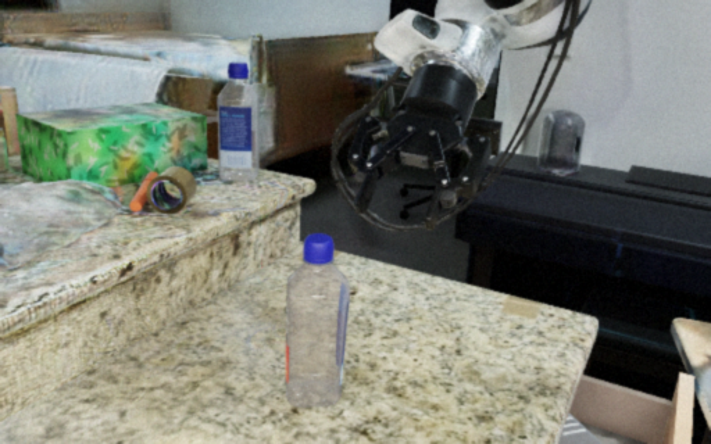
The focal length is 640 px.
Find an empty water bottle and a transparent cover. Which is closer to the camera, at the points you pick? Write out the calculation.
Empty water bottle: pixel (315, 290), depth ≈ 62.2 cm
Transparent cover: pixel (561, 129), depth ≈ 179.1 cm
Comparison: 62.2 < 179.1
Closer: empty water bottle
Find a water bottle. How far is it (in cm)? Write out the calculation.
Location: (243, 106)
Edge pixels: (238, 79), (238, 180)
Apparent size = 180 - 79 = 101 px
Actual size ≈ 15.5 cm
Depth = focal length · actual size / apparent size = 640 · 15.5 / 101 = 98.2 cm
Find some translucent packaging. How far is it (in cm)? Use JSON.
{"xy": [43, 204], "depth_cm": 75.7}
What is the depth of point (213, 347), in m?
0.769
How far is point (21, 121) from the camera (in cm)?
95.3
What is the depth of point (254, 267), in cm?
96.9
